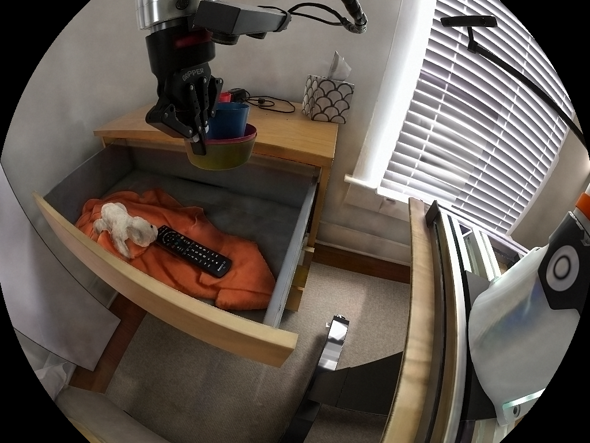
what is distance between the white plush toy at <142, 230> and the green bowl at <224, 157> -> Measured in 3D, the distance from the white plush toy at <142, 230> to the green bowl at <224, 157> is 25.5 centimeters.
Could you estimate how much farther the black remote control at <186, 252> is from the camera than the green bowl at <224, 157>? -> The camera's distance to the black remote control at <186, 252> is greater than its distance to the green bowl at <224, 157> by 12.7 centimeters.
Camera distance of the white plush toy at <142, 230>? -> The white plush toy at <142, 230> appears at a camera distance of 34.7 centimeters.
